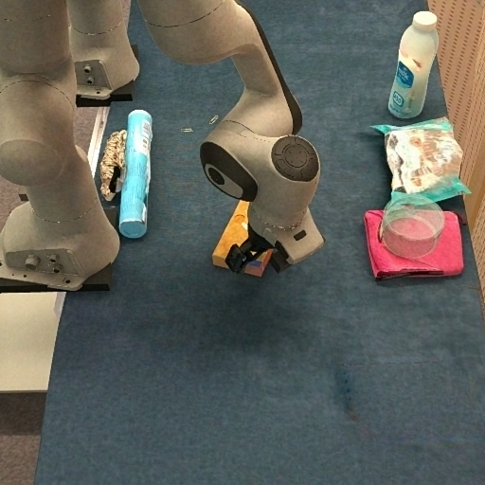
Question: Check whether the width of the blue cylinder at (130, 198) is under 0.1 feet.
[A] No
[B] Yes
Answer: [A]

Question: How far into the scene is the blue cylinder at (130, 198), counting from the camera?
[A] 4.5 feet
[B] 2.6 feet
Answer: [A]

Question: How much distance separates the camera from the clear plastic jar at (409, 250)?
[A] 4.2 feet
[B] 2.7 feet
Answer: [A]

